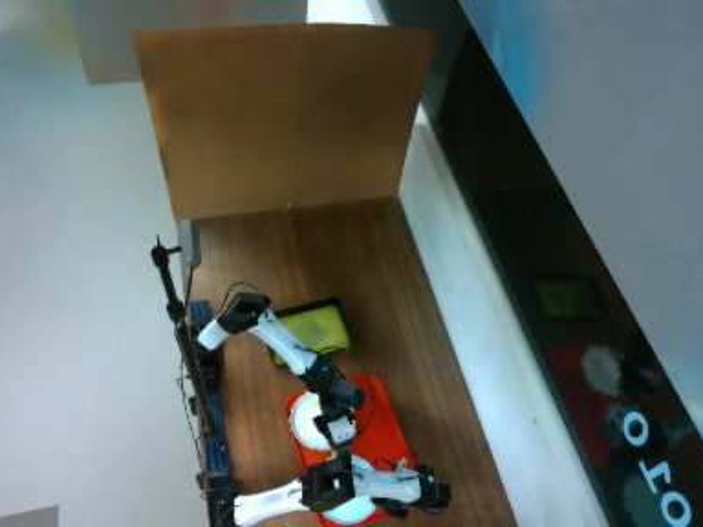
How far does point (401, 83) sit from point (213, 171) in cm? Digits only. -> 67
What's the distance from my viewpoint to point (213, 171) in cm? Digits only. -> 207
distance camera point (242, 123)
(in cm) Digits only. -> 194
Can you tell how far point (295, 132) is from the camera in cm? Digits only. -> 202
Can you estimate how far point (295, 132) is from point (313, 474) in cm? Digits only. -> 107
